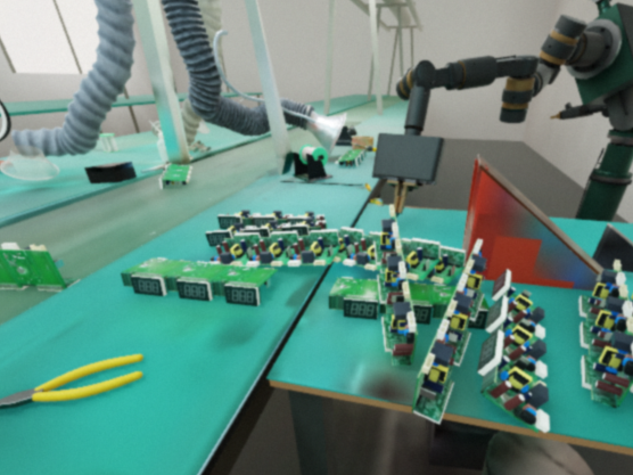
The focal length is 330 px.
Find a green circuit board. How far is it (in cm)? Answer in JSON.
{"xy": [306, 254], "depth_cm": 49.8}
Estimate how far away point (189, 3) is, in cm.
75.9
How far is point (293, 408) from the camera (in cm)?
39.6
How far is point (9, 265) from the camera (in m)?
0.48
